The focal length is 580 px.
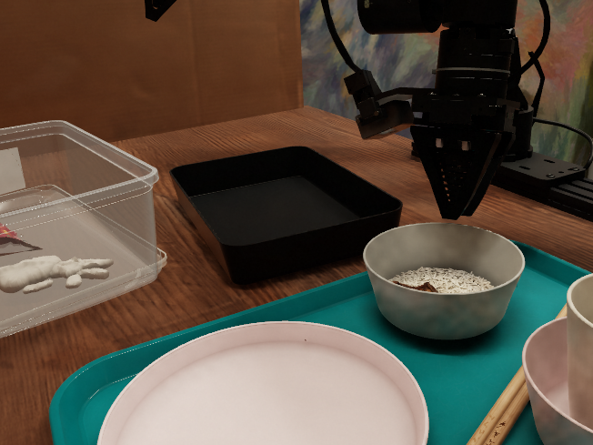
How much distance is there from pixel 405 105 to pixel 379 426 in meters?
0.287

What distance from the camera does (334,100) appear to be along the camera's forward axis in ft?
4.140

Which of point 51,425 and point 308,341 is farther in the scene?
point 308,341

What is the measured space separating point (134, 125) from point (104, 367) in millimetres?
726

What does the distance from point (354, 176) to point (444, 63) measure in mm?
218

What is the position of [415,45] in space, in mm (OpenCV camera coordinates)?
(269, -400, 1317)

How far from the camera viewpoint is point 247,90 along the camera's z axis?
114.2 centimetres

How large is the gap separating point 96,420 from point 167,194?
43.5cm

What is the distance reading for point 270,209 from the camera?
0.690 meters

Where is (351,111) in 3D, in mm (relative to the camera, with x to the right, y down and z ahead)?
(122, -246, 1292)

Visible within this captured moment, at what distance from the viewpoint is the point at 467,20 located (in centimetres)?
44.3

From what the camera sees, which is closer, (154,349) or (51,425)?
(51,425)

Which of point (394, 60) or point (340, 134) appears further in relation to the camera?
point (394, 60)

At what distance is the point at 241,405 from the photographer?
0.371 meters

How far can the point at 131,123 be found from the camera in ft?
3.464

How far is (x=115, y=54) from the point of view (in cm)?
100.5

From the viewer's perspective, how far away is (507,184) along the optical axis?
703 mm
